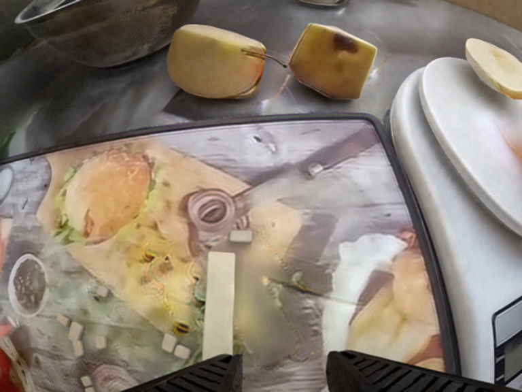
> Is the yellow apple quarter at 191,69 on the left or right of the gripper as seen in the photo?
left
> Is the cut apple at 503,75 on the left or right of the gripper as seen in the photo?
right
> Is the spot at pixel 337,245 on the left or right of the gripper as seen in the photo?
right
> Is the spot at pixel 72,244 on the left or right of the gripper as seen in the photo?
left
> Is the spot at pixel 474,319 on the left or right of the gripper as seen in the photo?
right
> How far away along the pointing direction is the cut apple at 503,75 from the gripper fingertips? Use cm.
5.0
